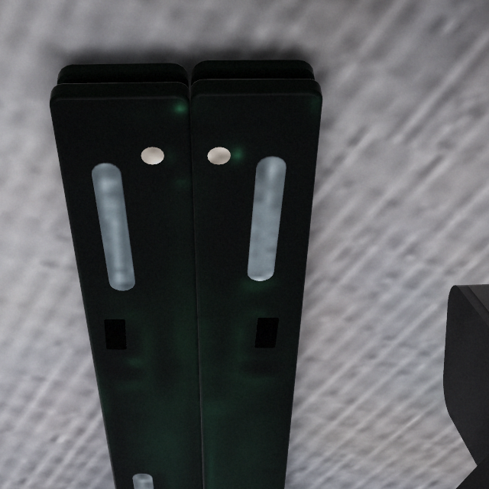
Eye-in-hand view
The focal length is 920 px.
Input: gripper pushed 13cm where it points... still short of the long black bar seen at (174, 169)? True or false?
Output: False
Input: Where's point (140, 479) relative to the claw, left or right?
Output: Left
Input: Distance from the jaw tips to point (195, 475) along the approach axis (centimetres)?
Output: ~14.0cm
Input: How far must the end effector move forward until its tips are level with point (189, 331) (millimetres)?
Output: ~102mm
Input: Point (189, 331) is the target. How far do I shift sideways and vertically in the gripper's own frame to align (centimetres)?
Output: 0.2cm to the right / 4.5cm down
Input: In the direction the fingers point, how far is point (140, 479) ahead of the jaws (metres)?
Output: ~0.141m
